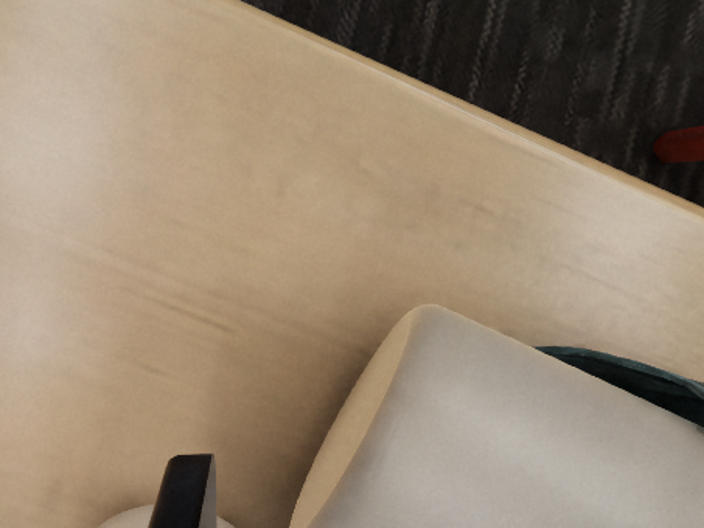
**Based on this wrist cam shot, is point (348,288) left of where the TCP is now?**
Yes

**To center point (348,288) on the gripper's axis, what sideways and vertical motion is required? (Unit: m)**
left: 0.015, down: 0.023

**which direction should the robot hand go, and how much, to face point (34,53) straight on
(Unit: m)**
left: 0.110, up: 0.049

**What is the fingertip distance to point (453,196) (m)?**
0.178

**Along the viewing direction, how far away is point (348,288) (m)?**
0.334

